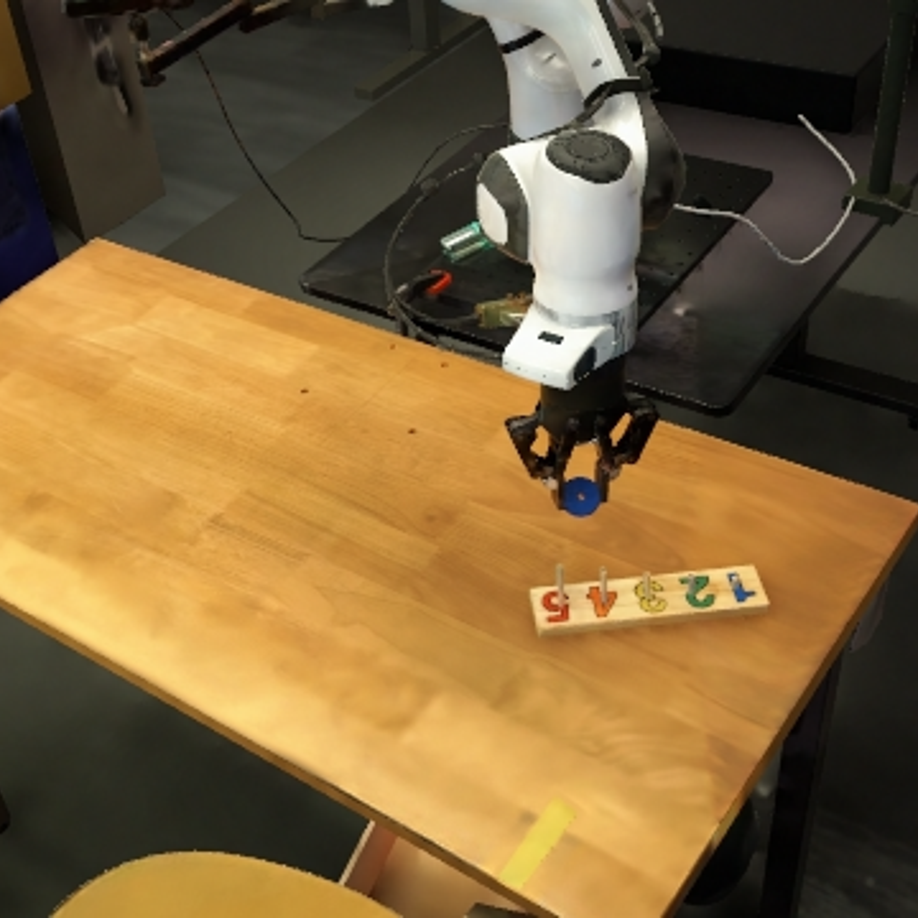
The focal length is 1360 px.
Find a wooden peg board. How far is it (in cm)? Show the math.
Position in the image: (592, 597)
Endpoints: (530, 602), (759, 580)
Size in the image = sqrt((759 - 530)^2 + (602 - 580)^2) = 230 px
Physical size: about 21.8 cm
Depth = focal length * physical size / size in the image = 1360 * 21.8 / 230 = 128.9 cm
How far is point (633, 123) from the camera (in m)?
1.174
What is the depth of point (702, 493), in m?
1.415
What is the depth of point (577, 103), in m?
1.605
